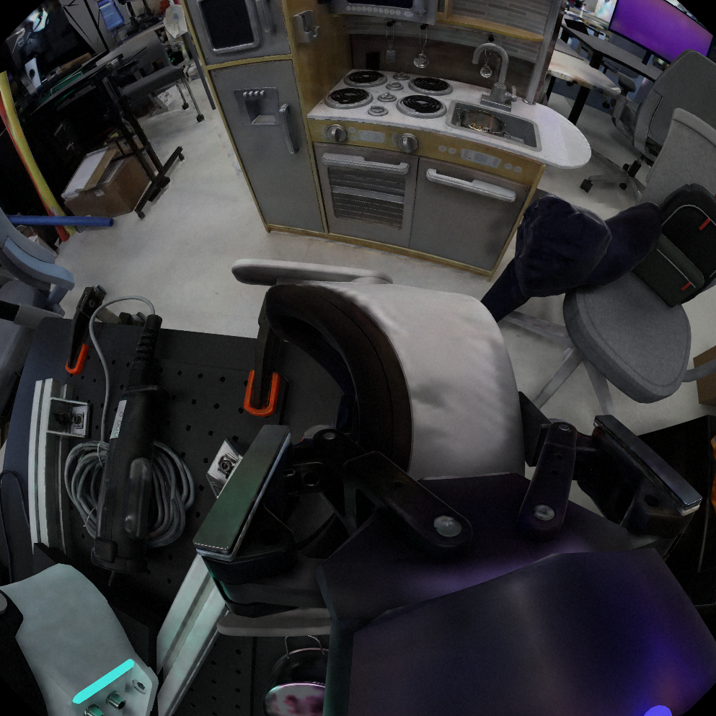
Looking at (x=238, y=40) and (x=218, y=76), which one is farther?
(x=218, y=76)

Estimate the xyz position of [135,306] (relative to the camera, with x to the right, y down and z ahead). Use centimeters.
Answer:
(-94.9, -22.2, 117.5)

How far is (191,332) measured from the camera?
1.056 ft

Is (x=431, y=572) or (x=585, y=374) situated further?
(x=585, y=374)

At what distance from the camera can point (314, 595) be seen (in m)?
0.06

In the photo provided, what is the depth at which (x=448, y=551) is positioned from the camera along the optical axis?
0.06 meters

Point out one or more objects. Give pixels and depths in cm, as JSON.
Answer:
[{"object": "desk chair", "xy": [603, 316], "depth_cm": 58.2}, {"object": "cabinet door", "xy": [467, 234], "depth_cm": 94.6}, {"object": "black cylinder", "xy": [130, 531], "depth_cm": 19.1}, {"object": "fridge door", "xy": [261, 125], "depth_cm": 74.9}, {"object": "navy jacket", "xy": [561, 241], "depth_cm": 42.1}]

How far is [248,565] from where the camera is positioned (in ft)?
0.20

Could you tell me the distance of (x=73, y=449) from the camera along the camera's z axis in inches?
9.61

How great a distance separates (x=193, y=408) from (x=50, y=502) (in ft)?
0.70

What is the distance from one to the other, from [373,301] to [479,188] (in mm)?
772

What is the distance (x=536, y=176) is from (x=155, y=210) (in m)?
1.71

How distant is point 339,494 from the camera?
0.12 m

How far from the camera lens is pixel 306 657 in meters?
0.20

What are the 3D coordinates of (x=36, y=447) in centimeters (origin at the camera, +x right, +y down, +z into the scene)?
(-35.9, 9.8, 23.3)

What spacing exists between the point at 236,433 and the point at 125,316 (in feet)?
0.89

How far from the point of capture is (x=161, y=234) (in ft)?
4.30

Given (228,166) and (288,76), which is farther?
(228,166)
